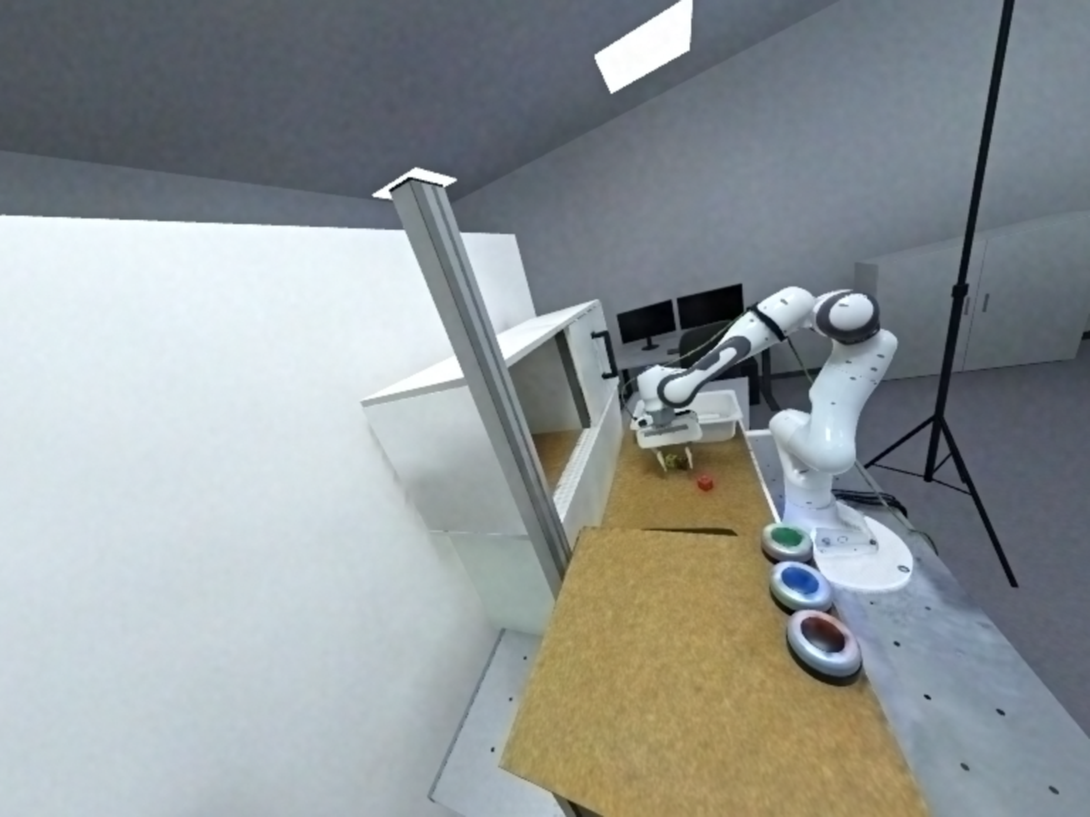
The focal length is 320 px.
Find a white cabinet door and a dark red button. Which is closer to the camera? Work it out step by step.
White cabinet door: pixel (592, 334), depth ~ 121.5 cm
Dark red button: pixel (836, 665), depth ~ 36.0 cm
Compare the depths: 36.0 < 121.5
Closer to the camera: dark red button
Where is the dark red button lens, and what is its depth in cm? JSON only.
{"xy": [825, 631], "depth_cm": 38.6}
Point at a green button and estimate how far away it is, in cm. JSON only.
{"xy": [775, 555], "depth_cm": 50.8}
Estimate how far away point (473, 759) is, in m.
0.735
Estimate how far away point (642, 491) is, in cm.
111.0
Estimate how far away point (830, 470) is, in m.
0.761
